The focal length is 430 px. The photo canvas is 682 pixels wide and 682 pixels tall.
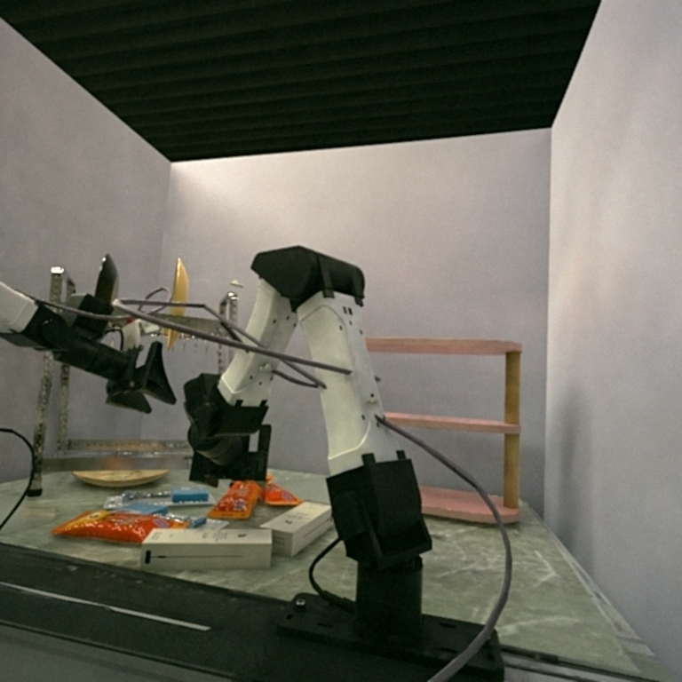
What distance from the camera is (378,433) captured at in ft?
1.413

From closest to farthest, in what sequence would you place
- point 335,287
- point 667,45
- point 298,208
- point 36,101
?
1. point 335,287
2. point 667,45
3. point 36,101
4. point 298,208

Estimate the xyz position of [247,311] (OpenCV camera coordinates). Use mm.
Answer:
(-298, -95, 1359)

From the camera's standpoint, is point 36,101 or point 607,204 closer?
point 607,204

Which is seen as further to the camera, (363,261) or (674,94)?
(363,261)

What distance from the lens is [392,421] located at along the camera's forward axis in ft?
2.920

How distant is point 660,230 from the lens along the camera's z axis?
1.801ft

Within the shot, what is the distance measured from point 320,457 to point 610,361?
79.8cm

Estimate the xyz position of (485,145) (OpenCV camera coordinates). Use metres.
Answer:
(0.416, -0.565, 1.232)

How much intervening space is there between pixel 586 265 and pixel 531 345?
0.330 m

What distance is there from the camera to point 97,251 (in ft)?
3.948

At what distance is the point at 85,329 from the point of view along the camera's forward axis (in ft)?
2.458

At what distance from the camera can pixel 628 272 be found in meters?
0.644

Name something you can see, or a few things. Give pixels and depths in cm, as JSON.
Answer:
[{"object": "silver metal dish rack", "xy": [146, 464], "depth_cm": 90.6}, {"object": "white box", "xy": [162, 542], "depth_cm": 55.2}, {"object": "orange razor pack", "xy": [241, 503], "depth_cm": 79.9}, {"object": "blue razor pack", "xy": [178, 497], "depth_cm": 82.3}]

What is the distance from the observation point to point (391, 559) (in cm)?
37.7

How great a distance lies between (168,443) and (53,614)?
30.39 inches

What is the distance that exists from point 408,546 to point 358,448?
0.334 feet

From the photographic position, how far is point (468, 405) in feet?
3.786
